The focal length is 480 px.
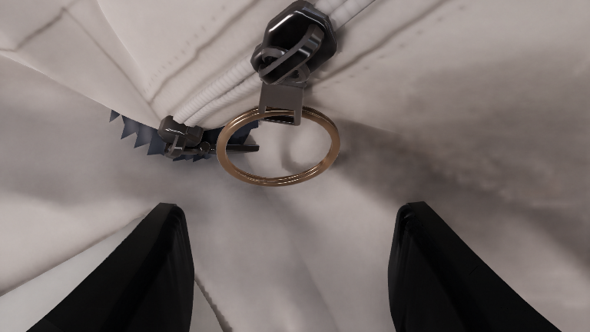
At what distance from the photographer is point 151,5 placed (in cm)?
8.7

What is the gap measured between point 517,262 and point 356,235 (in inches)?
1.54

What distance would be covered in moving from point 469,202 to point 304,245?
0.042m

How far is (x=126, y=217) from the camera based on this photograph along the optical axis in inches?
4.76

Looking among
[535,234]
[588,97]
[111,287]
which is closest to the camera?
[111,287]

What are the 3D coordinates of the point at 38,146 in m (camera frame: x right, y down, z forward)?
(-0.073, -0.006, 0.136)

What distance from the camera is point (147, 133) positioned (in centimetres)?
13.7

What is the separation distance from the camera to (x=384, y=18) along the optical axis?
75mm

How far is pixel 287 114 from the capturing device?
0.331 feet

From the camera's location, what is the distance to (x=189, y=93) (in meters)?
0.105

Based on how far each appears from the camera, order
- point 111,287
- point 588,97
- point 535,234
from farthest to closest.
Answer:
1. point 535,234
2. point 588,97
3. point 111,287

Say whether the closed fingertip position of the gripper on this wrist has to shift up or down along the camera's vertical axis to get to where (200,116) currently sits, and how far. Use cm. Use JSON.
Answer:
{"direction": "up", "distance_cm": 2.4}

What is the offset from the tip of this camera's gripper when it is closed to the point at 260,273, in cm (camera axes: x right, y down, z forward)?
(-0.9, 1.5, 2.6)

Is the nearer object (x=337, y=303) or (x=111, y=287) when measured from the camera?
(x=111, y=287)

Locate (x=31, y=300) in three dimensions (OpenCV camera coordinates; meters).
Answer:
(-0.063, 0.032, 0.115)

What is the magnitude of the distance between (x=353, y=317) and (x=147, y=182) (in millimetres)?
64

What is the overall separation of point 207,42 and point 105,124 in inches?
2.65

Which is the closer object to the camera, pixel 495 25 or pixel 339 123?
pixel 495 25

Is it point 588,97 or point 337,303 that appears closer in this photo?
point 588,97

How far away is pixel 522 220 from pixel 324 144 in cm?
5.1

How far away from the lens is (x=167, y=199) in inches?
4.79

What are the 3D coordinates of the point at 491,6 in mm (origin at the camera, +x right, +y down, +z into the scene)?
(30, -25, 74)

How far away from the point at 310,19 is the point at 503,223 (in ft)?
0.239

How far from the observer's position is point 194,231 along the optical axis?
0.121m

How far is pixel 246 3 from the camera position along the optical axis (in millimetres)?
77

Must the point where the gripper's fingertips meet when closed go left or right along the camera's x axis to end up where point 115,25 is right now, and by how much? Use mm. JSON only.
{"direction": "left", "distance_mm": 37}

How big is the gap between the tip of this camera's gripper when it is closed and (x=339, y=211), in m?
0.031
